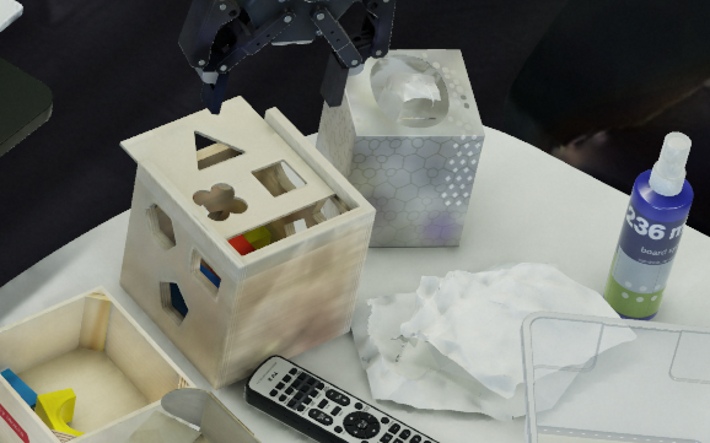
- Please compute the straight-line distance between the black silver remote control located at (297, 384) and the spray bottle located at (643, 265). In meters, please. Reply in plain English.
- The segment joining the black silver remote control located at (297, 384) and the spray bottle located at (643, 265) has a length of 0.32 m.
- Guess how far the black silver remote control located at (297, 384) is from the lens. In meters, please. Reply in plain English.
- From the lens, the black silver remote control located at (297, 384) is about 2.91 m away.
- depth from camera for the wooden shape sorter box located at (300, 288)
In meters, please. Reply in plain English.
- The wooden shape sorter box located at (300, 288) lies at roughly 2.90 m from the camera.
